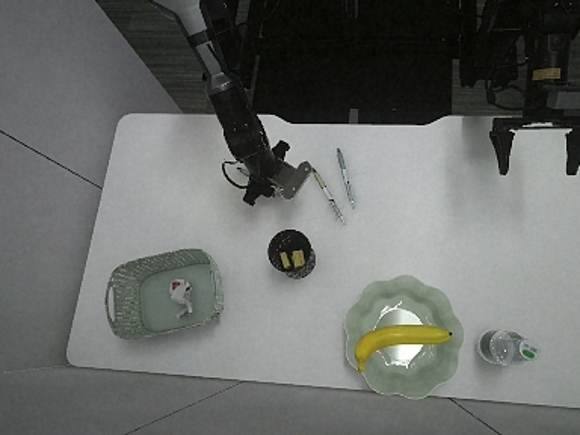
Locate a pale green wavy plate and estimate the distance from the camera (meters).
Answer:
(410, 381), 0.717 meters

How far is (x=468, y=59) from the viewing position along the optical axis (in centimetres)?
87.3

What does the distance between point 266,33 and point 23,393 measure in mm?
902

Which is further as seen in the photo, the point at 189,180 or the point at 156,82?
the point at 156,82

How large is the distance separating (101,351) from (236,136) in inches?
22.04

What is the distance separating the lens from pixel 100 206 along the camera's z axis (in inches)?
37.59

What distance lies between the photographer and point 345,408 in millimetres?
579

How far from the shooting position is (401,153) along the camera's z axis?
87.1cm

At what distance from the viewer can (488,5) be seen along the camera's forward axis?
0.732 meters

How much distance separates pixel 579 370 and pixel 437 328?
273 mm

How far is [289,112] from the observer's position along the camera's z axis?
0.981 meters

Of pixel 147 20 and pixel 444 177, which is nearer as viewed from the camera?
pixel 444 177

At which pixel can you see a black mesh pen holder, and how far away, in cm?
[296, 237], 81.2 cm

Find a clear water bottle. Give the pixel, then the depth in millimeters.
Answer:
(505, 343), 610 millimeters

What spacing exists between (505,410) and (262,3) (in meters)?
1.055

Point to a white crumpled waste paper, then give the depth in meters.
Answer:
[177,290], 0.847 meters

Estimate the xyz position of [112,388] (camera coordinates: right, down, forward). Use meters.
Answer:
(-0.276, 0.268, 0.638)

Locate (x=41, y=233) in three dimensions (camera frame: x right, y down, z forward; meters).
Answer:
(-0.485, 0.031, 0.809)

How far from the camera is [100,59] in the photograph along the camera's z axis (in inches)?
38.03

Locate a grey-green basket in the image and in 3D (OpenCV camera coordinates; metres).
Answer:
(153,316), at (-0.286, 0.209, 0.855)

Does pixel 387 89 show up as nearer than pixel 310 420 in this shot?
No

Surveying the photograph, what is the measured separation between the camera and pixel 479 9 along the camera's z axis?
179.4 centimetres

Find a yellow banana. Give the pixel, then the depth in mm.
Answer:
(410, 331), 726 mm
